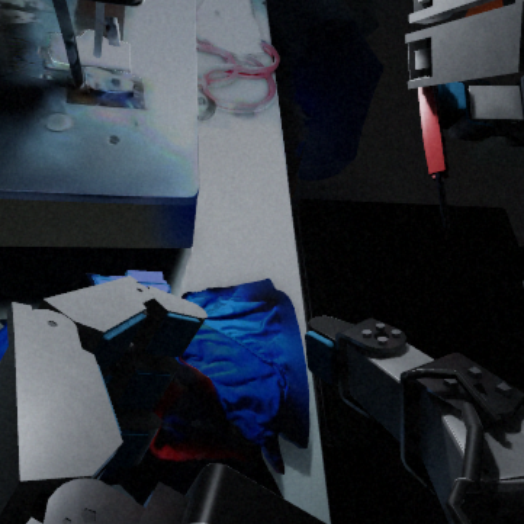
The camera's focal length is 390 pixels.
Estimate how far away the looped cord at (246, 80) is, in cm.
46.5
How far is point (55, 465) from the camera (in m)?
0.08
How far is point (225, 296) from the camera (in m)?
0.34
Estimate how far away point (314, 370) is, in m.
0.18
